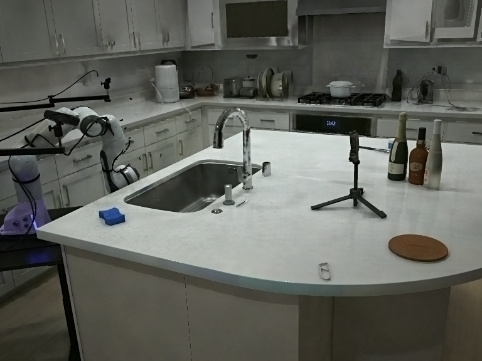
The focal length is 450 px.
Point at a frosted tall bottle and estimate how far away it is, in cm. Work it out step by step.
Location: (430, 177)
Edge pixels: (431, 189), (439, 119)
Size in the image = √((439 − 431)² + (189 − 119)²) = 70 px
Real size ≈ 30.8 cm
Depth = focal length × real size / size in the image = 450 × 30.8 / 70 = 198.0 cm
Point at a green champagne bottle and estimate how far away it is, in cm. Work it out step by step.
Location: (399, 146)
Edge pixels: (396, 181), (403, 112)
Size in the image = √((403 − 396)² + (181 − 112)²) = 69 px
Real size ≈ 32.0 cm
Depth = focal length × real size / size in the image = 450 × 32.0 / 69 = 208.7 cm
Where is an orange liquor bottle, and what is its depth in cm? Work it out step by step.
Location: (420, 162)
Edge pixels: (414, 184), (423, 127)
Size in the image = √((423 − 414)² + (184 − 127)²) = 58 px
Real size ≈ 26.3 cm
Depth = focal length × real size / size in the image = 450 × 26.3 / 58 = 204.1 cm
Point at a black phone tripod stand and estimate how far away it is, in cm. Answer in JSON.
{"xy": [353, 151], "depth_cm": 174.2}
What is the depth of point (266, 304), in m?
1.464
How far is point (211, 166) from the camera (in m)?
2.601
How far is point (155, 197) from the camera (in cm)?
224.2
